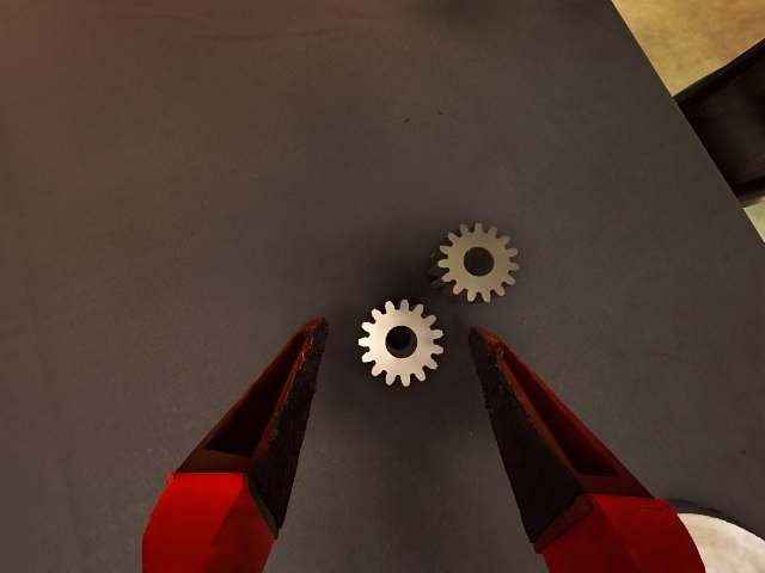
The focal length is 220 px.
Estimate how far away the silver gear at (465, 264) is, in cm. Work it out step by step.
True size ≈ 4.0 cm
Endpoints: (429, 270), (508, 258)
Size in pixels = sqrt((508 - 429)^2 + (270 - 258)^2) = 80 px
Depth = focal length * true size / size in pixels = 220 * 4.0 / 80 = 11.0 cm
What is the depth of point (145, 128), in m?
0.15
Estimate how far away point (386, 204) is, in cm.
14.4
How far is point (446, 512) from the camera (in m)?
0.12
